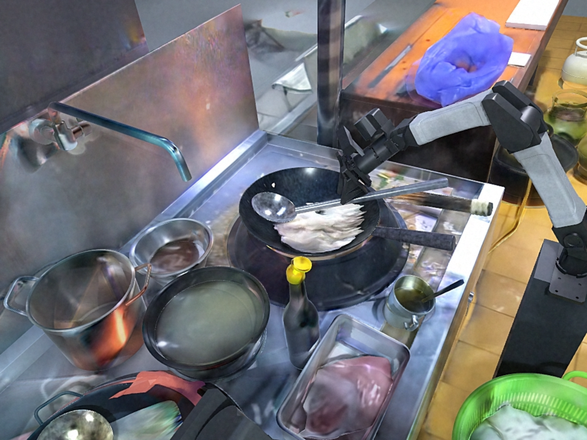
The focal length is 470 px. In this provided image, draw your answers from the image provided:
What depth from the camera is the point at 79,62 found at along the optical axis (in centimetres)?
116.0

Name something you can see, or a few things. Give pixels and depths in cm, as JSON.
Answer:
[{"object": "long silver metal ladle", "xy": [280, 212], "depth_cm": 128.7}, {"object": "plastic bag", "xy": [458, 75], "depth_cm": 146.4}, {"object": "tall steel stock pot", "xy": [77, 310], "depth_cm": 114.6}]

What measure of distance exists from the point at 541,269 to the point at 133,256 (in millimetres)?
980

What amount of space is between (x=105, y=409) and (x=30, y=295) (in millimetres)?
303

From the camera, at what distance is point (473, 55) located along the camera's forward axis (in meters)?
1.493

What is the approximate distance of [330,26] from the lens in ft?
4.935

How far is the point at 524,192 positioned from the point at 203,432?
2362mm

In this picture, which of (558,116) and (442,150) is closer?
(442,150)

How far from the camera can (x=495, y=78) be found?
143.7 centimetres

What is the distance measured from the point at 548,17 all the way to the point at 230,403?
216.4 centimetres

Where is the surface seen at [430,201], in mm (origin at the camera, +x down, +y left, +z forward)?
(-52, -385, 1313)

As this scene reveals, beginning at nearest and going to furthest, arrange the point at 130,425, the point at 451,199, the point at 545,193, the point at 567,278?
the point at 130,425 → the point at 545,193 → the point at 567,278 → the point at 451,199

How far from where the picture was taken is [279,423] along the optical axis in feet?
2.709

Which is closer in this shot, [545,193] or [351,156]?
[545,193]

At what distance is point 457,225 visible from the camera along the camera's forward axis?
4.406 ft

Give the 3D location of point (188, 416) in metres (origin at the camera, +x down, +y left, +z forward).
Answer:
(0.201, 0.107, 0.479)

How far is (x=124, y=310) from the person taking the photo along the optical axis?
3.250ft

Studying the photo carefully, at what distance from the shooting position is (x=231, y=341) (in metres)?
1.007
